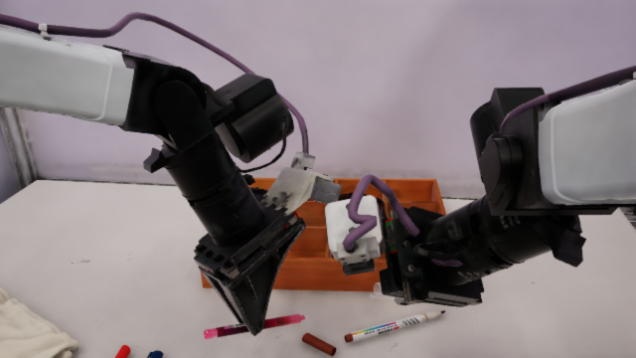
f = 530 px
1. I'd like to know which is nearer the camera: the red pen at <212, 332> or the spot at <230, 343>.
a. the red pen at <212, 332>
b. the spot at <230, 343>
a
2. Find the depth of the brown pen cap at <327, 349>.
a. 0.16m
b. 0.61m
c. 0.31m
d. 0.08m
b
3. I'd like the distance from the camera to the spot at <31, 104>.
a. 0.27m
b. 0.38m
b
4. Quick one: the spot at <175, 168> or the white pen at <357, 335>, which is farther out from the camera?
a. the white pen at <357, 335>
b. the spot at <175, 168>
a
